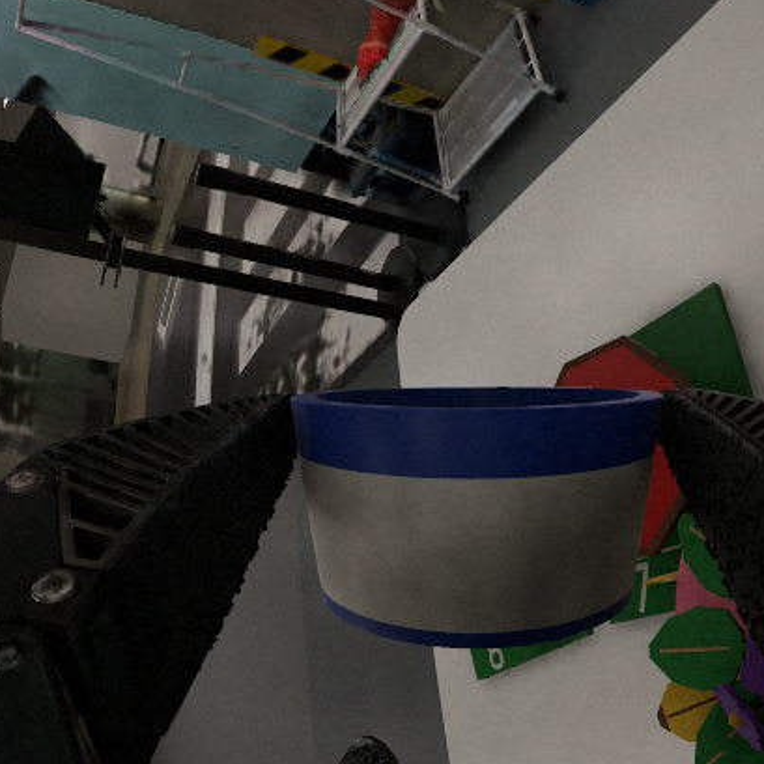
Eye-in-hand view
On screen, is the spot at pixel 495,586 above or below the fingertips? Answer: The spot at pixel 495,586 appears below the fingertips in the photo.
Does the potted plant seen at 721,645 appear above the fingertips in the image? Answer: No.
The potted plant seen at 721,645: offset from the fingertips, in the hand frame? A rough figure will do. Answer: 0.09m to the right, 0.12m down and 0.04m forward, gripper frame.
